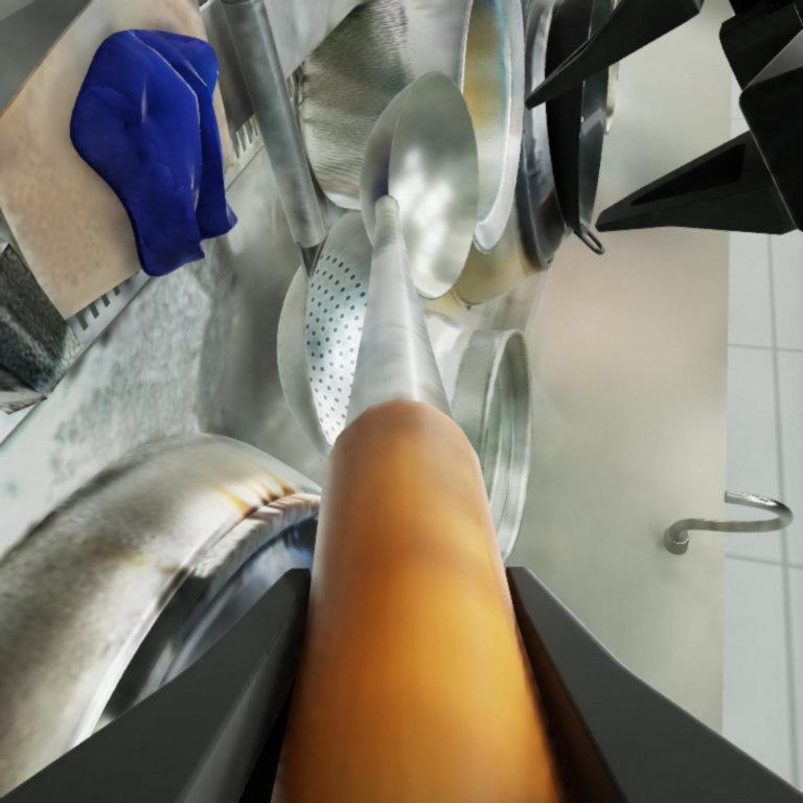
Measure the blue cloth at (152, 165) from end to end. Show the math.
True size ≈ 12.5 cm
Endpoints: (135, 29), (166, 274)
Size in the image = √((166 − 135)² + (274 − 29)²) = 247 px
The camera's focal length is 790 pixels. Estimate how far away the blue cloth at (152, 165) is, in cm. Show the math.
Depth = focal length × true size / size in the image = 790 × 12.5 / 247 = 40.0 cm
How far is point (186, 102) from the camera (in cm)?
40.7
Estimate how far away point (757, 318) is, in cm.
189.1
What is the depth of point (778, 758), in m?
1.169
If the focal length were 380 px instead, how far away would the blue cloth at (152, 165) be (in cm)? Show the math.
Depth = focal length × true size / size in the image = 380 × 12.5 / 247 = 19.2 cm
